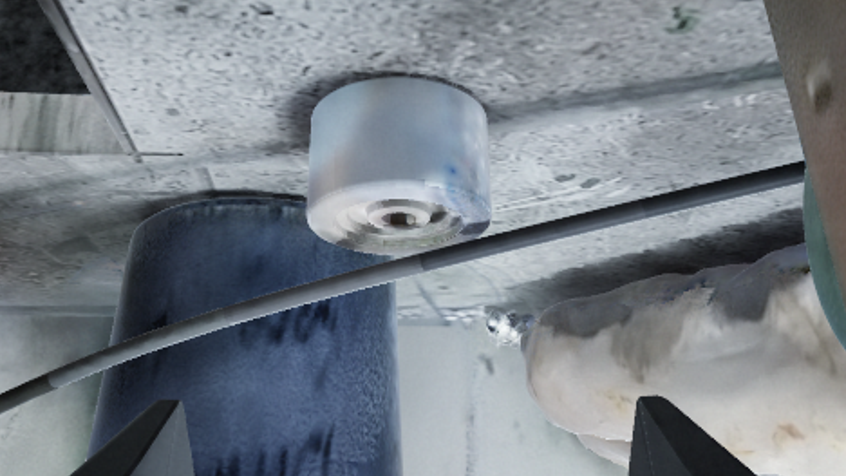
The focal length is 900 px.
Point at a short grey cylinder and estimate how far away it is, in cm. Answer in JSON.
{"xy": [400, 147], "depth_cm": 13.8}
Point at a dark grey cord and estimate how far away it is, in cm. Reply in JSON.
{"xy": [56, 375], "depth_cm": 16.2}
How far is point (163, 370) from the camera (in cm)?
16.9
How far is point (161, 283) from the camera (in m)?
0.18
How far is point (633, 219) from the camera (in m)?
0.14
